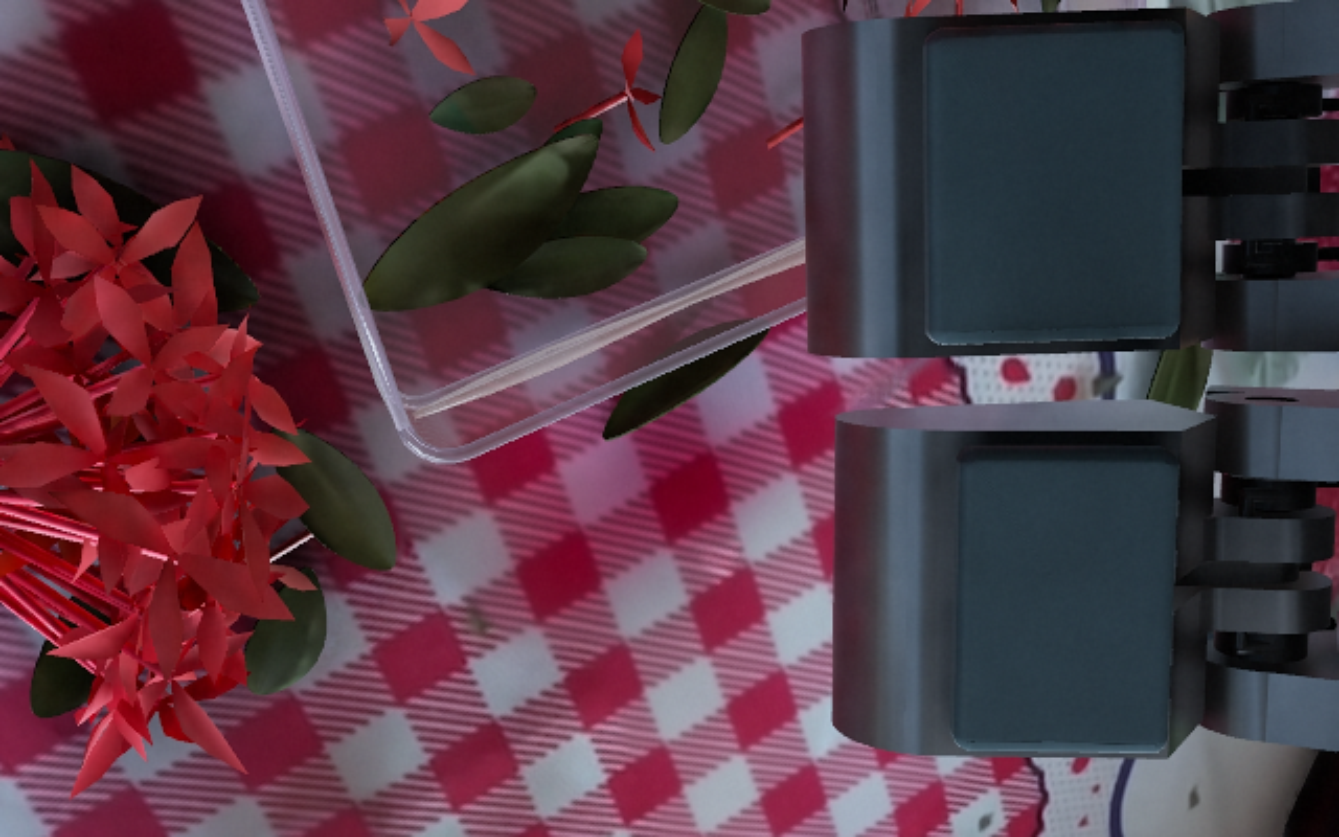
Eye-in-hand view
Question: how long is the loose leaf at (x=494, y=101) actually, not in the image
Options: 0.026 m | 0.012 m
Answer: 0.012 m

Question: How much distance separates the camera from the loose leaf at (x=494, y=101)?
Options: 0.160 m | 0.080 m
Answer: 0.160 m

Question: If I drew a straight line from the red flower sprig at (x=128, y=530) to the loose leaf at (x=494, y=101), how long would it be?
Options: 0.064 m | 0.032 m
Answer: 0.064 m

